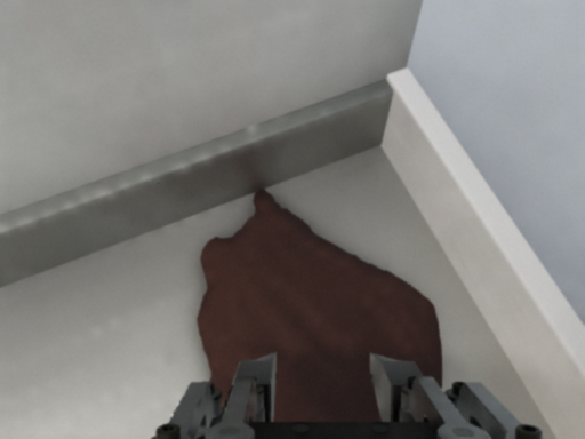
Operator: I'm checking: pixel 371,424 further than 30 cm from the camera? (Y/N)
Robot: N
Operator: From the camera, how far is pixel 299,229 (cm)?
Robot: 27.7 cm
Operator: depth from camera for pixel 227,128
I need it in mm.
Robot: 252 mm
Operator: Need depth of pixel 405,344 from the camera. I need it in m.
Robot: 0.248 m
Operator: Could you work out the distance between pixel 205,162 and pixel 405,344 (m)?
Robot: 0.129 m
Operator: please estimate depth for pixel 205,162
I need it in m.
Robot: 0.251 m
